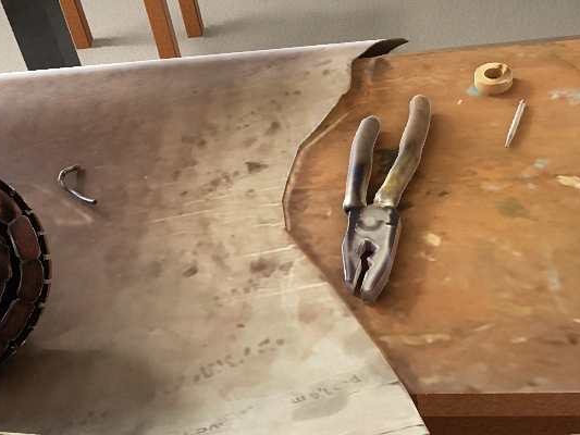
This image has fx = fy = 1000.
The camera sees point (465, 148) at a depth of 703 mm.
In this photo, of the pliers at (378, 232) and point (501, 390), the more distant one is the pliers at (378, 232).
Given point (533, 401) and the bent wire scrap at (94, 202), the farther one from the lens is the bent wire scrap at (94, 202).
Measured from the camera, point (34, 286) is 594 mm away.
The distance from the camera to point (243, 246) comes out to 664 mm.
